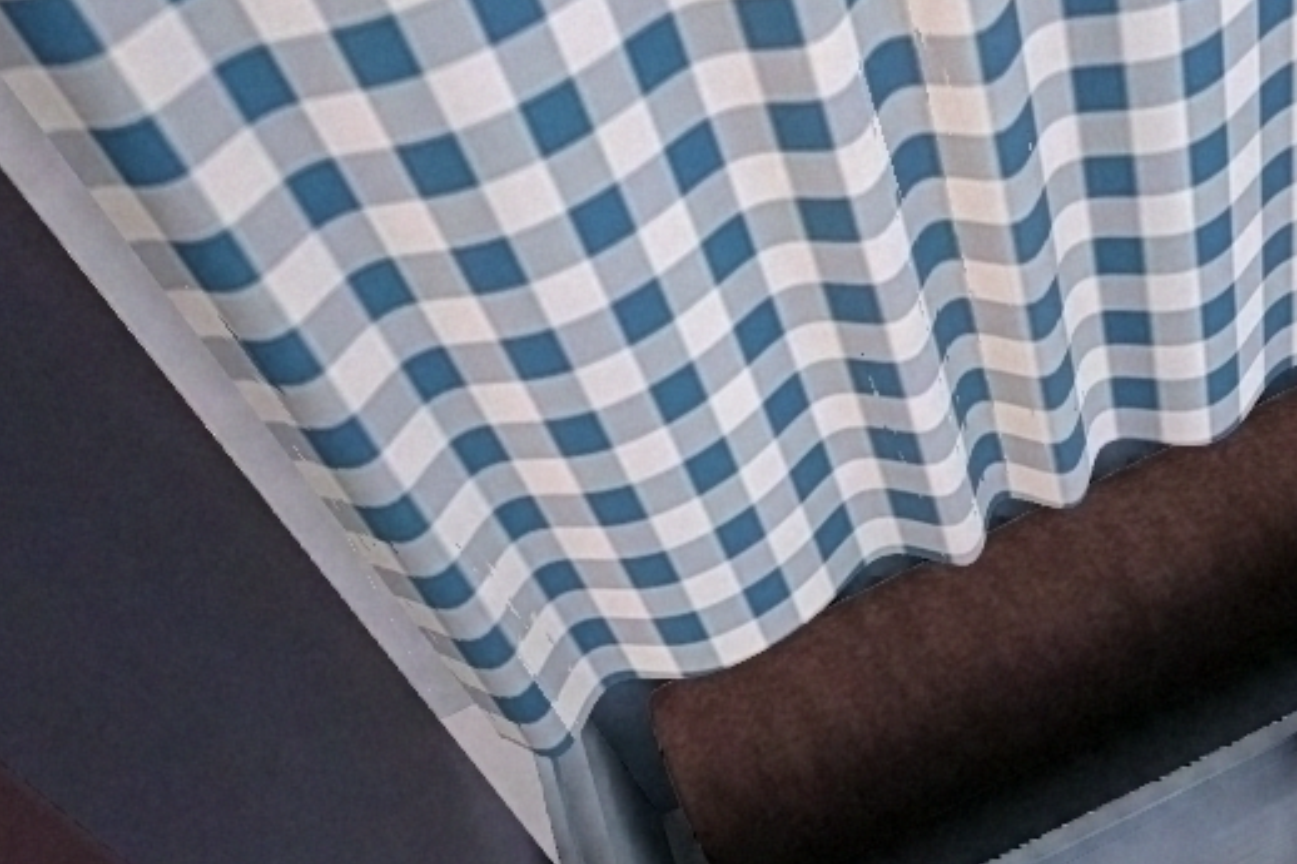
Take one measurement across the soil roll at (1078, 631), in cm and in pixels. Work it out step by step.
Real size ~ 5.6 cm
Endpoints: (1022, 516), (1122, 723)
Apparent size = sqrt((1122 - 1022)**2 + (723 - 516)**2) = 230 px
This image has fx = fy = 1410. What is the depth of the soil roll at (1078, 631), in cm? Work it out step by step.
Distance from the camera = focal length * real size / apparent size = 1410 * 5.6 / 230 = 34.3 cm
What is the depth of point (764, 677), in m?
0.339
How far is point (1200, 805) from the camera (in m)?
0.302
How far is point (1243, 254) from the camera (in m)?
0.252
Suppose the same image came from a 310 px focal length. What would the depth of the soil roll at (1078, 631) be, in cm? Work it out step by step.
Distance from the camera = focal length * real size / apparent size = 310 * 5.6 / 230 = 7.5 cm
